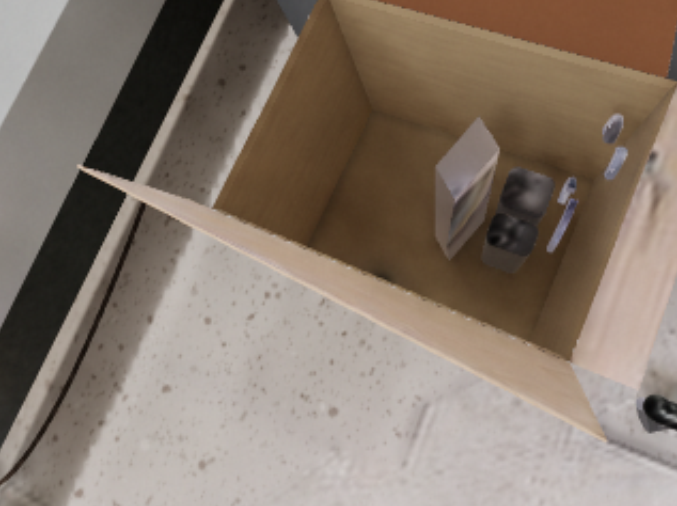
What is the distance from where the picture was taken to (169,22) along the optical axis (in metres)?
0.83

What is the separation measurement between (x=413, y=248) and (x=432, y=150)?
6.73 inches

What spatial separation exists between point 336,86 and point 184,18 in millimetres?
306

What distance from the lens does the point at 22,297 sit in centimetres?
78.6

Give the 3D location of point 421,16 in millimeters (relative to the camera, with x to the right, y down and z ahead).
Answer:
(94, -265, 569)

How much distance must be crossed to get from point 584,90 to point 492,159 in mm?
135

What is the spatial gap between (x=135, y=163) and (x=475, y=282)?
580mm

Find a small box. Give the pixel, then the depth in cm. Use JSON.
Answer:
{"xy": [468, 210], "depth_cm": 65.6}

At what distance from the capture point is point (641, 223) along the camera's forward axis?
1.590 ft

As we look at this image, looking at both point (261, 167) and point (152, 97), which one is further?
point (152, 97)

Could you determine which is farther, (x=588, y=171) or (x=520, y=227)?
(x=588, y=171)

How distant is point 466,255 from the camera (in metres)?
0.83

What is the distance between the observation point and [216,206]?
0.59 m

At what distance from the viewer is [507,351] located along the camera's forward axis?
0.43 meters

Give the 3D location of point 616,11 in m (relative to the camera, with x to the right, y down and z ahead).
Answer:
(0.251, -0.218, 0.444)

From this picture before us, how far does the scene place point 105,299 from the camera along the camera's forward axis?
965 mm

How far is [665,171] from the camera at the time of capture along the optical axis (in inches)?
19.14

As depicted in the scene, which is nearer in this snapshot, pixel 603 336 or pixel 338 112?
pixel 603 336
